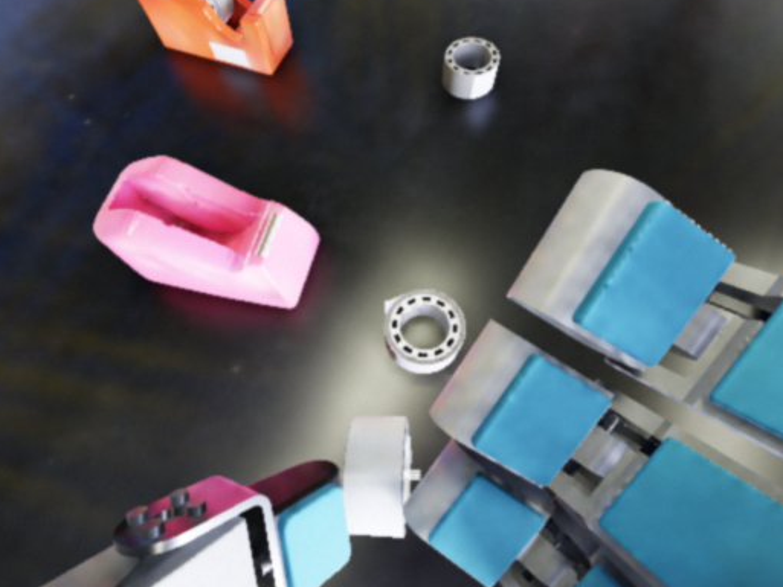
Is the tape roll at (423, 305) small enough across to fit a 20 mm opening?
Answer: No
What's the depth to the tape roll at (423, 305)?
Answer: Roughly 201 mm from the viewpoint.
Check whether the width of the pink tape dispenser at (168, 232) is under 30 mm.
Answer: No
